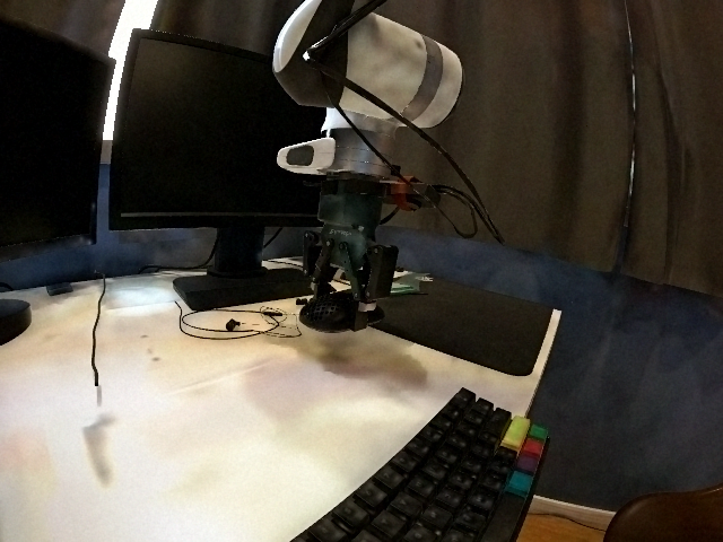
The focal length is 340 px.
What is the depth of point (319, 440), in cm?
25.4
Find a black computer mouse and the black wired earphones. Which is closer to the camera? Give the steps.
Black computer mouse: at (321, 318), depth ≈ 37.8 cm
Black wired earphones: at (233, 324), depth ≈ 44.5 cm
Depths: 37.8 < 44.5
Answer: black computer mouse
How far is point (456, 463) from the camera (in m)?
0.20
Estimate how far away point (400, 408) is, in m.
0.32
